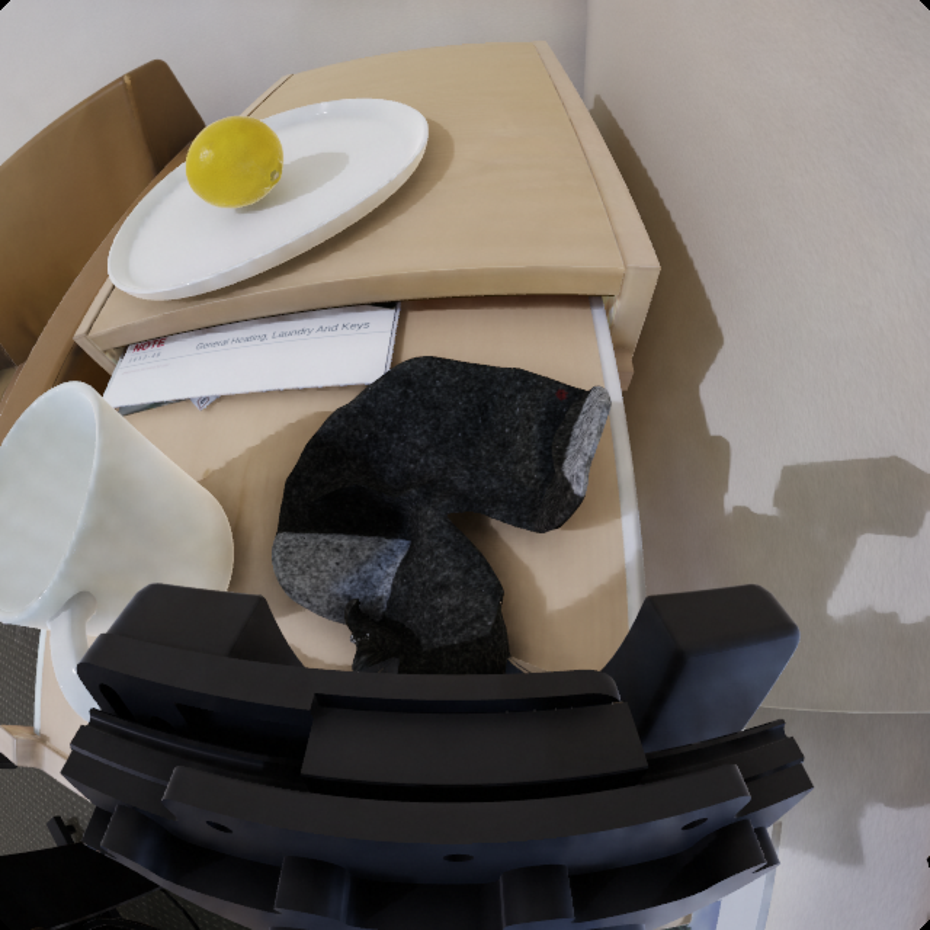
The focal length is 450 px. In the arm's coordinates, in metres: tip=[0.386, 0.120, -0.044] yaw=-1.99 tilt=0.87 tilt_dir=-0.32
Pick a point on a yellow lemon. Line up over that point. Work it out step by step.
Yellow lemon: at (224, 153)
Spot straight below the gripper: (458, 667)
Offset right in the picture ≈ -0.133 m
Offset up in the picture ≈ 0.260 m
Picture right, in the arm's axes = (cos(yaw), sin(yaw)) = (cos(-1.99), sin(-1.99)) = (-0.407, -0.913)
Picture up, in the arm's axes = (-sin(yaw), cos(yaw)) = (0.913, -0.407)
Move = offset right × picture right + offset up × picture up = -0.133 × (-0.407, -0.913) + 0.260 × (0.913, -0.407) = (0.292, 0.016) m
Goal = tip + move = (0.386, 0.120) + (0.292, 0.016) = (0.678, 0.136) m
Length of the move = √(0.292² + 0.016²) = 0.292 m
Lined up before moving (within 0.02 m)? 0.292 ≥ 0.02, so no
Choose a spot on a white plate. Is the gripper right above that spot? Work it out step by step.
White plate: at (218, 249)
Spot straight below the gripper: (458, 667)
Offset right in the picture ≈ -0.150 m
Offset up in the picture ≈ 0.228 m
Picture right, in the arm's axes = (cos(yaw), sin(yaw)) = (cos(-1.99), sin(-1.99)) = (-0.407, -0.913)
Picture up, in the arm's axes = (-sin(yaw), cos(yaw)) = (0.913, -0.407)
Move = offset right × picture right + offset up × picture up = -0.150 × (-0.407, -0.913) + 0.228 × (0.913, -0.407) = (0.269, 0.044) m
Goal = tip + move = (0.386, 0.120) + (0.269, 0.044) = (0.655, 0.164) m
Length of the move = √(0.269² + 0.044²) = 0.273 m
Lined up (within 0.02 m)? 0.273 ≥ 0.02, so no
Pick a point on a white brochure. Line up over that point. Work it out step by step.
White brochure: at (237, 361)
Spot straight below the gripper: (458, 667)
Offset right in the picture ≈ -0.131 m
Offset up in the picture ≈ 0.161 m
Picture right, in the arm's axes = (cos(yaw), sin(yaw)) = (cos(-1.99), sin(-1.99)) = (-0.407, -0.913)
Picture up, in the arm's axes = (-sin(yaw), cos(yaw)) = (0.913, -0.407)
Move = offset right × picture right + offset up × picture up = -0.131 × (-0.407, -0.913) + 0.161 × (0.913, -0.407) = (0.200, 0.054) m
Goal = tip + move = (0.386, 0.120) + (0.200, 0.054) = (0.586, 0.174) m
Length of the move = √(0.200² + 0.054²) = 0.207 m
Lined up before moving (within 0.02 m)? 0.207 ≥ 0.02, so no
